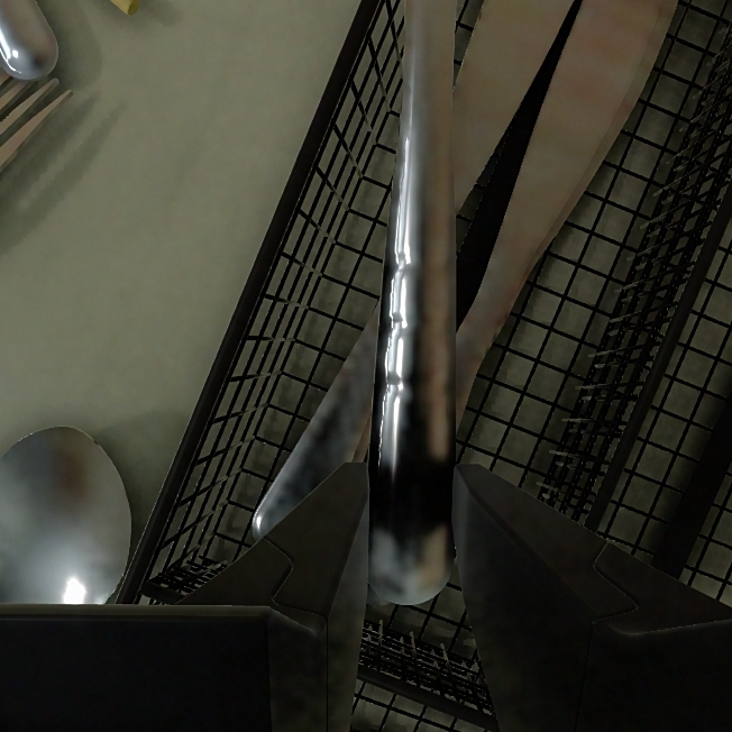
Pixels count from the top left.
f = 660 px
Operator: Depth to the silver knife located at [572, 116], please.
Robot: 18.0 cm.
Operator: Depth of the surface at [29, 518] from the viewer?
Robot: 17.4 cm.
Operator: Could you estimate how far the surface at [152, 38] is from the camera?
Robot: 18.0 cm.
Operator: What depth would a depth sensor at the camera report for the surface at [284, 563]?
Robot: 7.0 cm.
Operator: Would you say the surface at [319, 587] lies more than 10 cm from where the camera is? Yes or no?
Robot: No.
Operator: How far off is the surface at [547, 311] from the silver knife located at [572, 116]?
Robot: 5.2 cm.
